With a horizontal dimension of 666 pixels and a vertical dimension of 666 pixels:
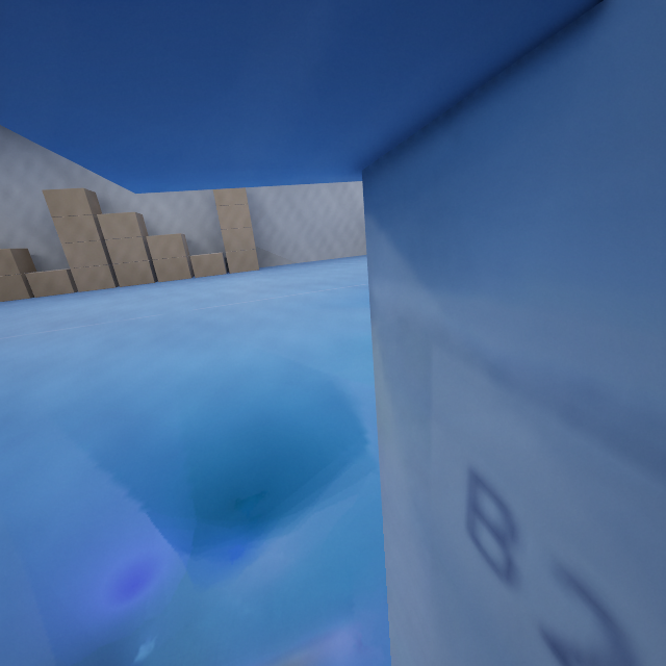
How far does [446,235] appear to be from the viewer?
0.169ft

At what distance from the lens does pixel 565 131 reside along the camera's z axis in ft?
0.099

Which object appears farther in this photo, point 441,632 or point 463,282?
point 441,632

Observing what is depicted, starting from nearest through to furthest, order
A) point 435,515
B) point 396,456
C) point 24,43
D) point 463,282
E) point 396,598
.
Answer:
point 24,43 → point 463,282 → point 435,515 → point 396,456 → point 396,598

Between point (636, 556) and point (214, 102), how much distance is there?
0.068m

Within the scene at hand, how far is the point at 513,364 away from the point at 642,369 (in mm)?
15

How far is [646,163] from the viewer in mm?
24

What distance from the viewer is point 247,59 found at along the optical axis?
2.9 centimetres

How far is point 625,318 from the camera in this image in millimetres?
28

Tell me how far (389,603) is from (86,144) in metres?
0.188

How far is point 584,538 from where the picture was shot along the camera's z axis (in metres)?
0.035

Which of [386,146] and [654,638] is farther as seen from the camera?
[386,146]

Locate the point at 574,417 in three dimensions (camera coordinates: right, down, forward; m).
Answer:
(0.028, 0.010, 0.034)

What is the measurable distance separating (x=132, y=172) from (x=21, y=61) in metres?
0.041

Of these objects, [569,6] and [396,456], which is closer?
[569,6]

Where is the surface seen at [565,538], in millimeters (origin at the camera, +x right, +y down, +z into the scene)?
(29, 26, 38)

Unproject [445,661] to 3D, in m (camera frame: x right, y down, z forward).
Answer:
(0.031, 0.091, 0.083)

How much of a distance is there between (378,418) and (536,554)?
6.6 centimetres

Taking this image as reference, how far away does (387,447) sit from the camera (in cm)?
10.3

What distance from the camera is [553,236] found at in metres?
0.033

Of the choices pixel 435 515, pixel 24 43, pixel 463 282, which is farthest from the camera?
pixel 435 515

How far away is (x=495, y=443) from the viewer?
0.157 feet
